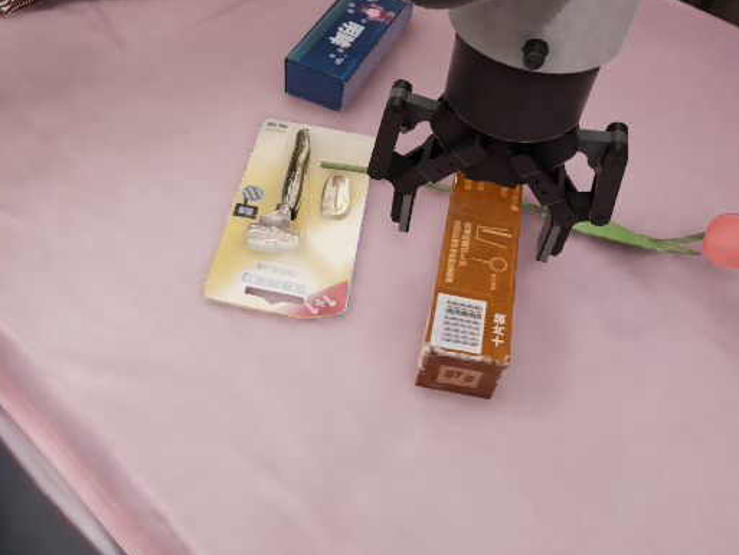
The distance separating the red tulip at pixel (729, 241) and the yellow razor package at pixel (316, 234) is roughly 10.9 inches.
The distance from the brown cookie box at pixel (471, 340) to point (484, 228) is 3.4 inches.
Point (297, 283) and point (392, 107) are 5.8 inches apart.
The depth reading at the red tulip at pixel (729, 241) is 18.7 inches.
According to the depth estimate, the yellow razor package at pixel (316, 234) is 20.6 inches from the camera.
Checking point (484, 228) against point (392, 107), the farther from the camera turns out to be point (484, 228).
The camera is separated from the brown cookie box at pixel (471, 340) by 16.5 inches.
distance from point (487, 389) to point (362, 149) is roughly 9.2 inches
